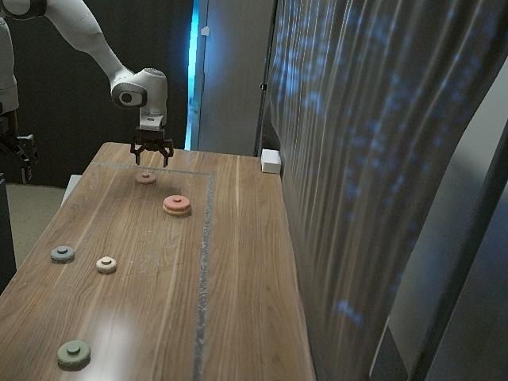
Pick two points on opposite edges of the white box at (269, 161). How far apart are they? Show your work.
Actual size ≈ 7.8 cm
Edges: (261, 161), (280, 161)
Apparent size = 280 − 261 = 19 px
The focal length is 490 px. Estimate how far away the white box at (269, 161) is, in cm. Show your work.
Distance from the camera = focal length × actual size / apparent size = 490 × 7.8 / 19 = 201.2 cm
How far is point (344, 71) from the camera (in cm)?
96.6
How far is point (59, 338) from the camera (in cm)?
106.2
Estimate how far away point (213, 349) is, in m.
1.086
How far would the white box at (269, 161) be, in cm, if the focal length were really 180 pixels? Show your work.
Distance from the camera = focal length × actual size / apparent size = 180 × 7.8 / 19 = 73.9 cm
